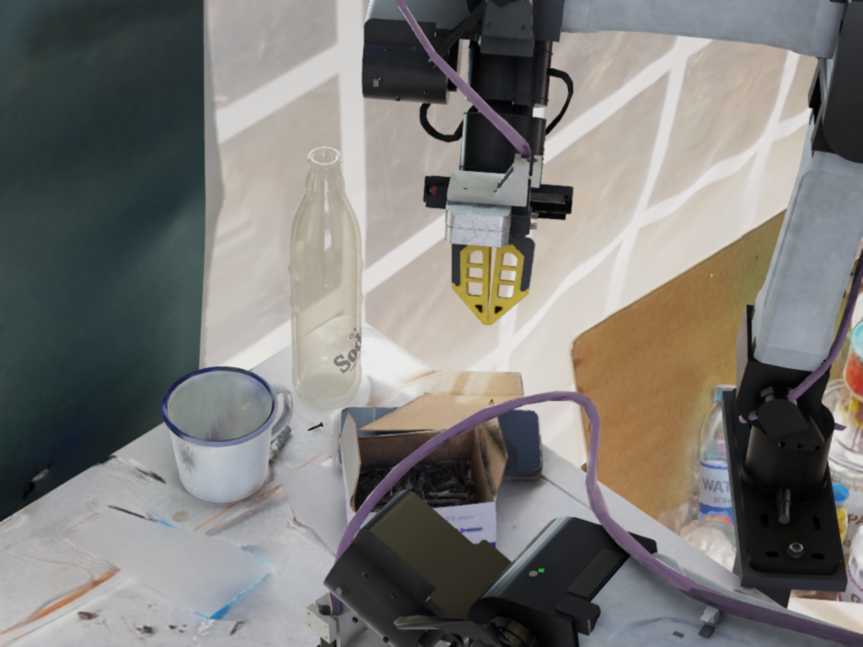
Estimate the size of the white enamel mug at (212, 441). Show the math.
Physical size ≈ 10.7 cm
Edges: (190, 493), (244, 369)
Apparent size = √((244 - 190)² + (493 - 369)²) = 135 px
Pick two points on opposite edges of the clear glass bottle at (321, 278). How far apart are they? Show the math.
Physical size ≈ 5.8 cm
Edges: (289, 278), (362, 278)
Apparent size = 362 - 289 = 73 px
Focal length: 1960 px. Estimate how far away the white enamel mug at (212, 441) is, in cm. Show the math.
Distance from the camera = focal length × physical size / apparent size = 1960 × 10.7 / 135 = 155.3 cm
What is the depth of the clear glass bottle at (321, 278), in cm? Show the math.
Distance from the camera = focal length × physical size / apparent size = 1960 × 5.8 / 73 = 155.7 cm
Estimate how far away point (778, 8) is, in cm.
126.8
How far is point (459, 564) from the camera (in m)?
0.993
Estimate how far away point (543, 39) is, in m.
1.292
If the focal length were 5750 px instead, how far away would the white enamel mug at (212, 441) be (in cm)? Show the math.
Distance from the camera = focal length × physical size / apparent size = 5750 × 10.7 / 135 = 455.7 cm
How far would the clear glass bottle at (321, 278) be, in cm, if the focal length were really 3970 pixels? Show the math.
Distance from the camera = focal length × physical size / apparent size = 3970 × 5.8 / 73 = 315.4 cm
